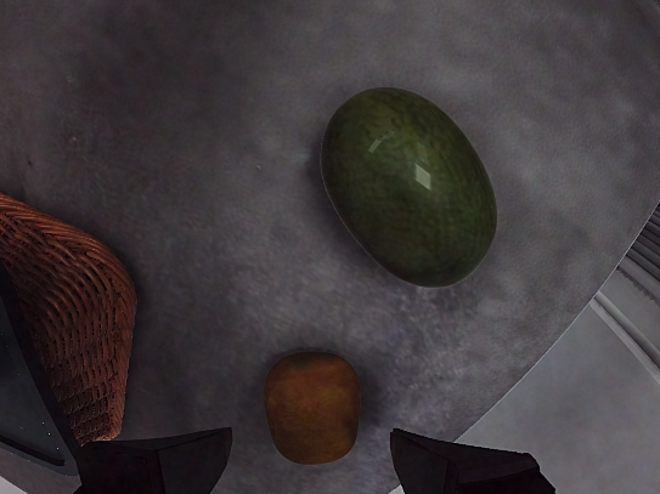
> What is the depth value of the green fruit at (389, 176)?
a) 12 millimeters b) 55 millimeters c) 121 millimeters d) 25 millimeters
c)
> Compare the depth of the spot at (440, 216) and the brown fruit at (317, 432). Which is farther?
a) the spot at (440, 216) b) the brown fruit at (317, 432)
b)
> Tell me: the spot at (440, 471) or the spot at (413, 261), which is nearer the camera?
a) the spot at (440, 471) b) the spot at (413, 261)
a)
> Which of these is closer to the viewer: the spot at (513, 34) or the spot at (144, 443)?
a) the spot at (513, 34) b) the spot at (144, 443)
b)
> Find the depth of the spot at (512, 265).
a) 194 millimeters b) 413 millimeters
a)
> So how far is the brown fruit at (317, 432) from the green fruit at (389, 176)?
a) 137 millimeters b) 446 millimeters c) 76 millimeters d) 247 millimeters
a)
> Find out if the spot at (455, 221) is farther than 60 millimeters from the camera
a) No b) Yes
b)
